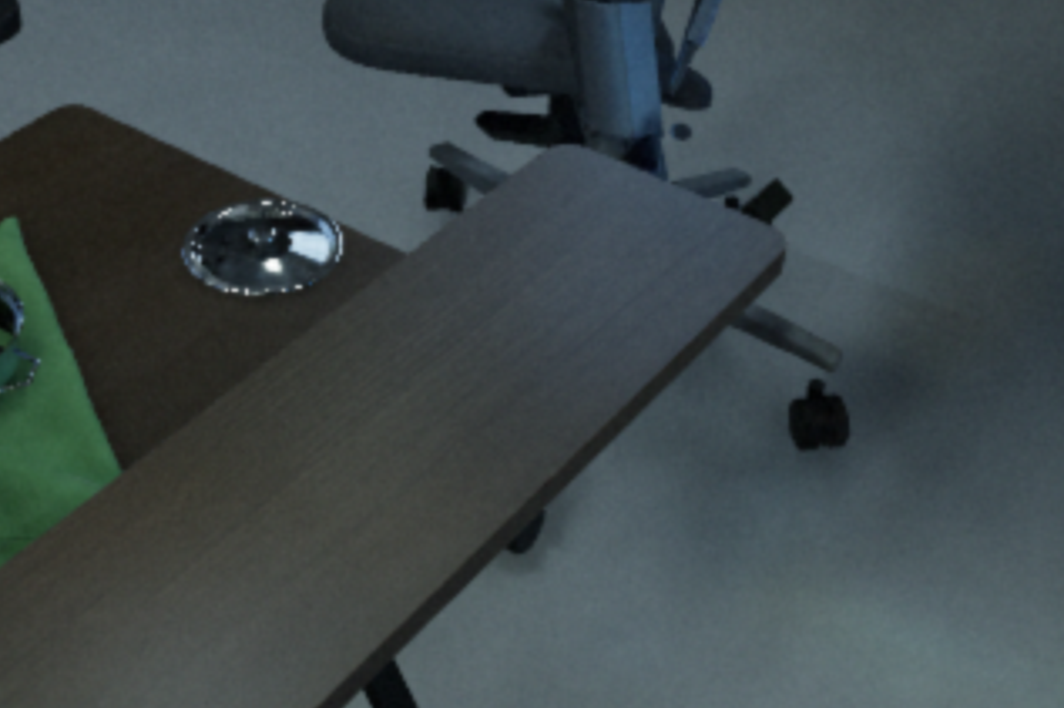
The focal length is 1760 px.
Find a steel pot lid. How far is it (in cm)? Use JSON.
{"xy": [290, 253], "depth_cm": 108.3}
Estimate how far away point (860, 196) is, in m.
2.396
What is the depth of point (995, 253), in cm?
230.1
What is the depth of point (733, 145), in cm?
248.6
